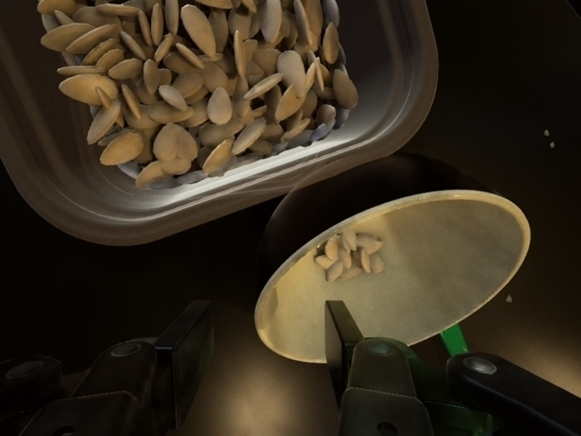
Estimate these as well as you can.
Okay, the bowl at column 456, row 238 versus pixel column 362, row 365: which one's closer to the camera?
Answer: Pixel column 362, row 365.
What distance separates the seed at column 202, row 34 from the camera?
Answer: 115 mm.
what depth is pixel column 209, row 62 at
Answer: 123 mm.
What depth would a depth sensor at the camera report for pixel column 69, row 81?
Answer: 108 mm.
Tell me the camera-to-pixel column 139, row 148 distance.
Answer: 126 mm.
